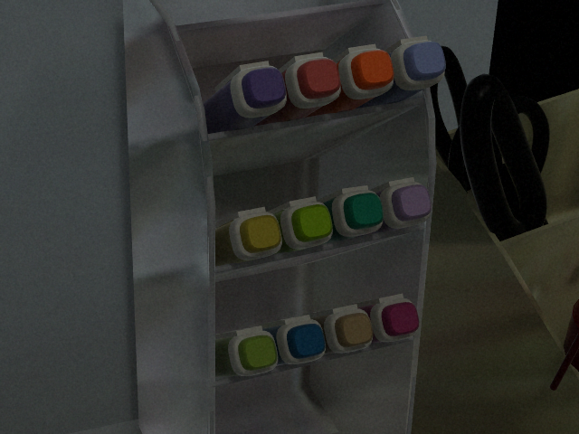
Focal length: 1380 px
which one is more distant the purple highlighter at x=242, y=103 or the black-handled scissors at x=502, y=202
The black-handled scissors
Need the farther of the surface at x=534, y=151 and the lime green highlighter at x=243, y=351 from the camera.
The surface at x=534, y=151
Need depth of the surface at x=414, y=120 from the camera. No need to be exact.
About 0.45 m
How far from the camera would you say the surface at x=217, y=119 is? No need to be exact.
About 0.42 m
